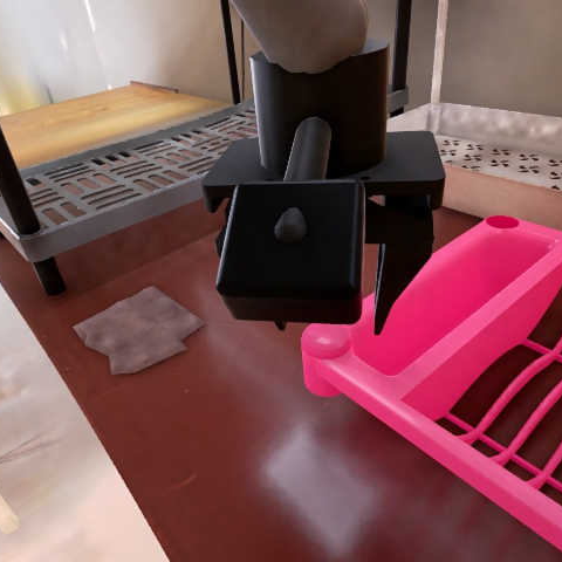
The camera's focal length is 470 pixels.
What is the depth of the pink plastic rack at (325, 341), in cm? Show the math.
Actual size ≈ 2.9 cm
Endpoints: (301, 341), (350, 341)
Size in the image = 350 - 301 = 49 px
Depth = focal length * actual size / size in the image = 470 * 2.9 / 49 = 27.8 cm
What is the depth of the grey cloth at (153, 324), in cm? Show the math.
Actual size ≈ 8.0 cm
Endpoints: (99, 351), (184, 309)
Size in the image = sqrt((184 - 99)^2 + (351 - 309)^2) = 95 px
Depth = focal length * actual size / size in the image = 470 * 8.0 / 95 = 39.6 cm
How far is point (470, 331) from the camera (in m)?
0.28
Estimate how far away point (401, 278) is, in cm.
21.4
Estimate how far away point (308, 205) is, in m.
0.14
